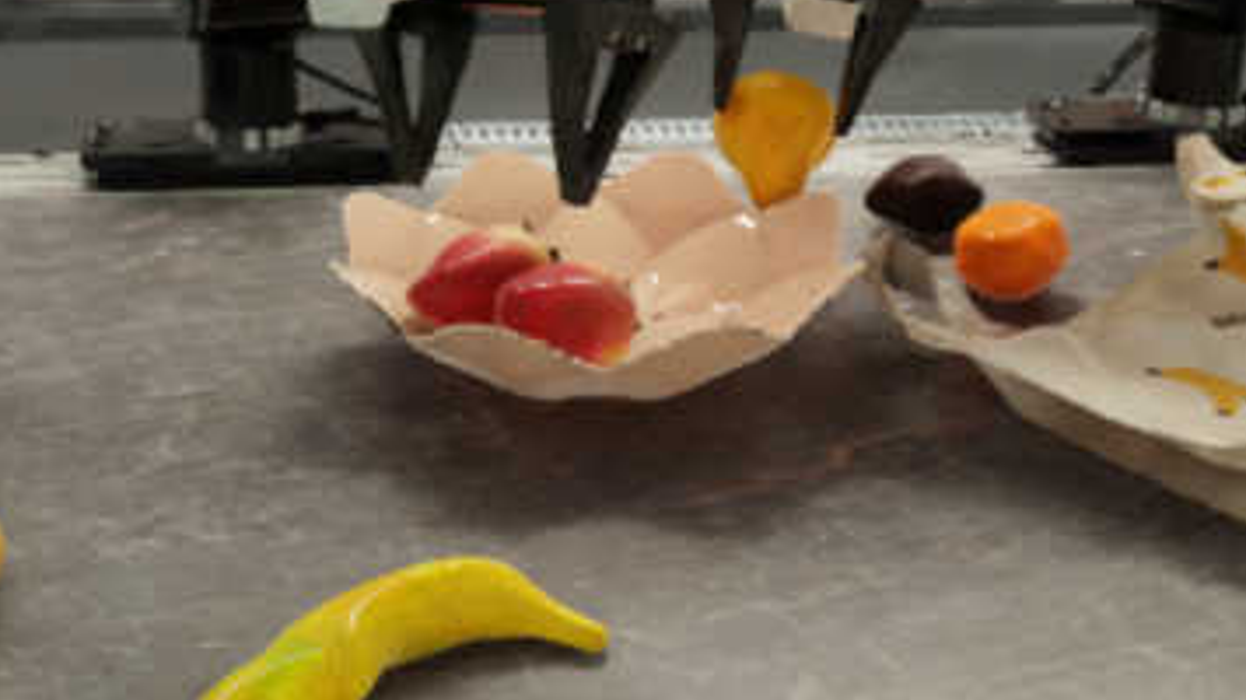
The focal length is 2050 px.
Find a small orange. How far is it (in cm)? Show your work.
Pixel: (1016, 250)
Edge pixels: (956, 252), (1067, 252)
Size in pixels = 1067 - 956 = 111 px
Physical size ≈ 5.7 cm
Depth = focal length * physical size / size in pixels = 2050 * 5.7 / 111 = 105.3 cm
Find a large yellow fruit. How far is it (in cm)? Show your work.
Pixel: (771, 162)
Edge pixels: (728, 164), (830, 98)
Size in pixels = sqrt((830 - 728)^2 + (164 - 98)^2) = 121 px
Physical size ≈ 6.1 cm
Depth = focal length * physical size / size in pixels = 2050 * 6.1 / 121 = 103.3 cm
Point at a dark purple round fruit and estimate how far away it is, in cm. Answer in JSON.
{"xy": [929, 180], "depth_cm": 115.0}
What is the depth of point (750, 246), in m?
1.028
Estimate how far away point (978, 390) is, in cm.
98.4
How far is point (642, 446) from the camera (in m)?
0.919
